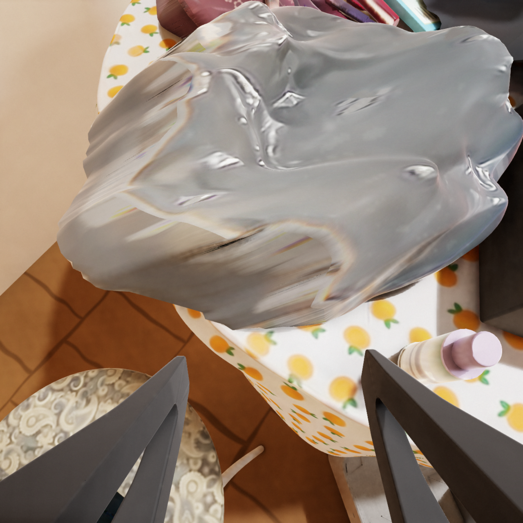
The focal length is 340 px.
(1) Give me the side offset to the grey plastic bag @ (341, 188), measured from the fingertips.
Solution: right: 3.7 centimetres
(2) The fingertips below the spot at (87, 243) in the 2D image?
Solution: yes
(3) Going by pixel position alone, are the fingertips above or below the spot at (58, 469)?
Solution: above
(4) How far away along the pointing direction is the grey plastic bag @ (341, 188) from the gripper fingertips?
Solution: 9.7 centimetres
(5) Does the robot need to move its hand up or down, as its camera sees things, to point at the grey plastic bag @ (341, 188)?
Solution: up
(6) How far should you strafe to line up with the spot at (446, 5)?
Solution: right: 17.7 centimetres
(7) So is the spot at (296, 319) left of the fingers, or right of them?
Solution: right
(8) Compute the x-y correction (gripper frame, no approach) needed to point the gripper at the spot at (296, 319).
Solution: right: 1.8 centimetres, down: 5.6 centimetres
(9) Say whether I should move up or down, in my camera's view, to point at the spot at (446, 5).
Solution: up
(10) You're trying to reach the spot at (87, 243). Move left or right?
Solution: left
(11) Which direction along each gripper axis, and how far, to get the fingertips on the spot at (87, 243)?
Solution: left: 13.3 centimetres, down: 1.5 centimetres, forward: 13.7 centimetres
